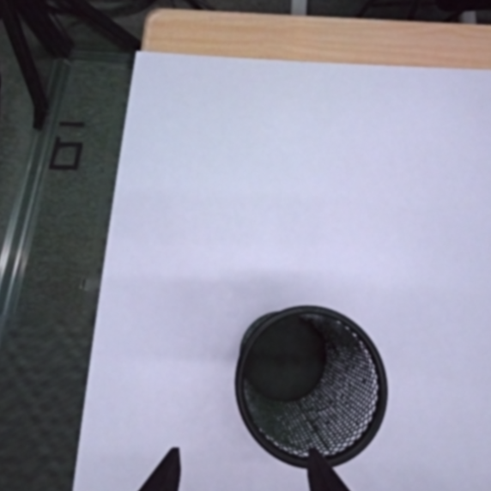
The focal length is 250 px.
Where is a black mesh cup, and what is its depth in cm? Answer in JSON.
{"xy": [290, 372], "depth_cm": 23.6}
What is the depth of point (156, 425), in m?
0.23
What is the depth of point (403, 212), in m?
0.27
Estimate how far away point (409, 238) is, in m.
0.26
